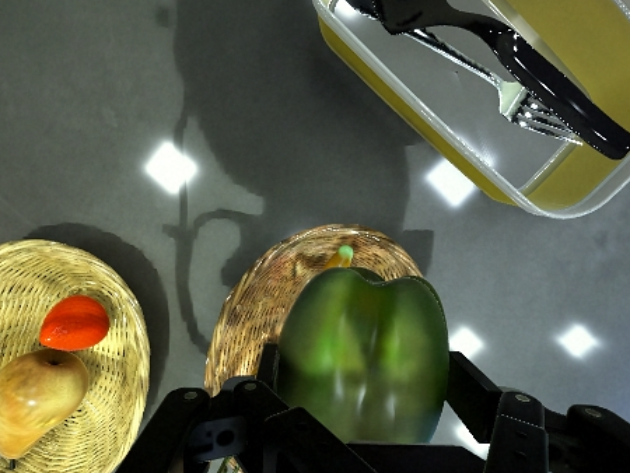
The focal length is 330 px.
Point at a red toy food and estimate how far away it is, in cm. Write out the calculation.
Location: (67, 315)
Opposite edges: (74, 295), (74, 349)
Size in pixels = 349 − 295 = 54 px
True size ≈ 4.4 cm
Depth = focal length × true size / size in pixels = 330 × 4.4 / 54 = 26.9 cm
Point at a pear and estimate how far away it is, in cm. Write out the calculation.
Location: (38, 374)
Opposite edges: (1, 369), (55, 426)
Size in pixels = √((55 − 1)² + (426 − 369)²) = 79 px
True size ≈ 6.1 cm
Depth = focal length × true size / size in pixels = 330 × 6.1 / 79 = 25.5 cm
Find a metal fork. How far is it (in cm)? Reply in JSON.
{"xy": [511, 105], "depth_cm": 25.2}
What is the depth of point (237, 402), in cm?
10.5
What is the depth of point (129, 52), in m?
0.25
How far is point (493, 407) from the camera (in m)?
0.12
